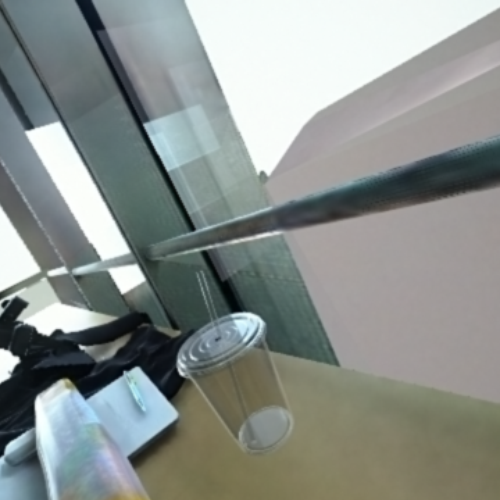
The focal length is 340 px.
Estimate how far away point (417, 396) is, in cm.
31.3
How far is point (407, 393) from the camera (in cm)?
32.1
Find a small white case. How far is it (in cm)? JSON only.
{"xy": [11, 456], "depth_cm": 46.6}
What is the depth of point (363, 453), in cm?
28.6
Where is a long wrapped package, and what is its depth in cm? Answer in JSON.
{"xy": [109, 490], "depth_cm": 26.6}
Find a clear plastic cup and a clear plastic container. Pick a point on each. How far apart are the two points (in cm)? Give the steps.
Clear plastic cup: at (267, 410), depth: about 31.5 cm
Clear plastic container: at (199, 353), depth: about 32.2 cm
Difference in the image plane: about 8.1 cm
Depth difference = 32.2 - 31.5 = 0.7 cm
Distance = sqrt(difference in the image plane^2 + depth difference^2) = sqrt(8.1^2 + 0.7^2) = 8.1 cm
